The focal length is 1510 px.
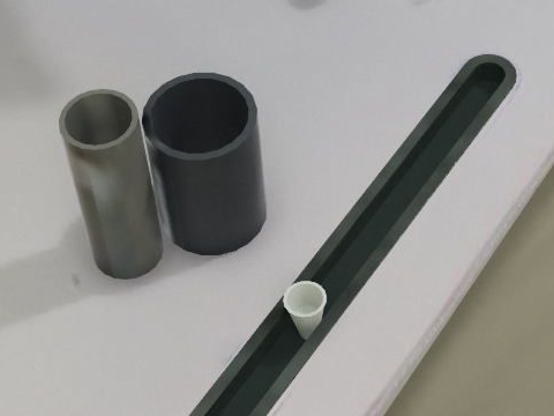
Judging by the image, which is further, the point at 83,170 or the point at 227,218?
the point at 227,218

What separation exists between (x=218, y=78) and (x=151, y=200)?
0.050m

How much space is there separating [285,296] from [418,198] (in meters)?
0.072

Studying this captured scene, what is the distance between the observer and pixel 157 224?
554mm

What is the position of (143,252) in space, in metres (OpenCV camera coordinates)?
(-0.049, 0.016, 0.553)

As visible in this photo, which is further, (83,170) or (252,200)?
(252,200)

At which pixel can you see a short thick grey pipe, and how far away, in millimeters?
(215, 203), 541 millimeters

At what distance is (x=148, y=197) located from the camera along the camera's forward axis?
0.536m

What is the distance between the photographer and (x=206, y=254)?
566 mm

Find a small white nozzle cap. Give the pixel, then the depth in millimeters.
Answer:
[309,312], 546 millimeters

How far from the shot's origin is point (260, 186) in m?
0.556

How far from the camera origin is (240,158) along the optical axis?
1.737 ft

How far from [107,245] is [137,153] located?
4.6cm

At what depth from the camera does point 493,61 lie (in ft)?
2.021

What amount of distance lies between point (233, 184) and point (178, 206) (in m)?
0.023

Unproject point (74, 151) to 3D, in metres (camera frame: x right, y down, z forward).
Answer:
(-0.068, -0.019, 0.507)

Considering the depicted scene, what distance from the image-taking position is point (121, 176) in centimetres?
51.6

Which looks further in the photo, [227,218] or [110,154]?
[227,218]

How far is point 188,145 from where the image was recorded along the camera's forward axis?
57.1 cm
